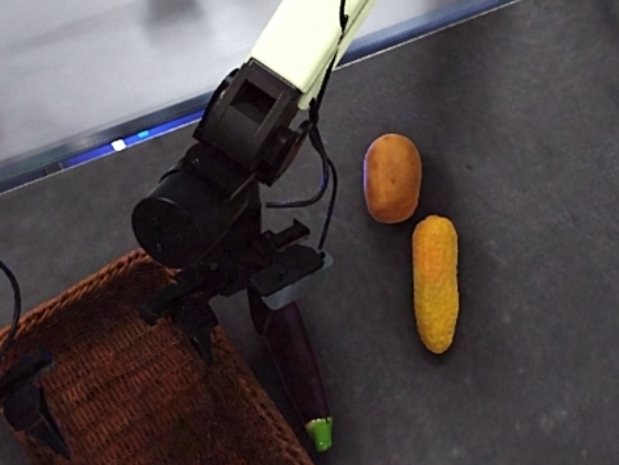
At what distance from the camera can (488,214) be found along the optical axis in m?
1.07

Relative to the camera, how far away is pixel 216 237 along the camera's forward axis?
0.76 m

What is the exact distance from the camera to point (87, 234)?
3.377 feet

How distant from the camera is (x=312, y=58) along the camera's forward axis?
2.409 feet

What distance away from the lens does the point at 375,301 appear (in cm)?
103.1

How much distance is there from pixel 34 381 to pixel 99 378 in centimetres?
15.2

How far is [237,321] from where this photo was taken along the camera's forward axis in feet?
3.33

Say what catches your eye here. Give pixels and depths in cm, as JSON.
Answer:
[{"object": "brown potato vegetable", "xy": [389, 204], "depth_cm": 100.7}, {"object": "yellow vegetable", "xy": [436, 280], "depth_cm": 100.1}, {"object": "purple eggplant vegetable", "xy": [316, 410], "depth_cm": 96.2}]

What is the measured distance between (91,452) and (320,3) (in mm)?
475

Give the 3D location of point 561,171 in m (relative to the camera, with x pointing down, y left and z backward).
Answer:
(-0.065, -0.268, -1.087)

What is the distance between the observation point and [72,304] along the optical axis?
95.2 cm

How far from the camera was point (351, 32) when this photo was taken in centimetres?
75.0

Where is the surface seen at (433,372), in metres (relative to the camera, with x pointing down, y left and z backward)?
(0.136, -0.121, -1.015)

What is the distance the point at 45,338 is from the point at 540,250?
19.49 inches
